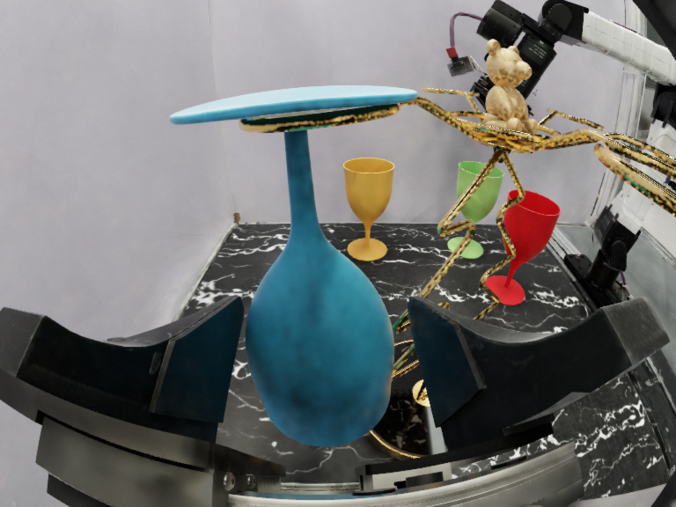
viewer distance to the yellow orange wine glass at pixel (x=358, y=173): 17 inches
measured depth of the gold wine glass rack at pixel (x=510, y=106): 4 inches
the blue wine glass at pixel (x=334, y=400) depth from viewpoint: 4 inches
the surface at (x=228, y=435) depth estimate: 10 inches
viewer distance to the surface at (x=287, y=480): 9 inches
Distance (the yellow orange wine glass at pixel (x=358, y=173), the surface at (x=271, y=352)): 14 inches
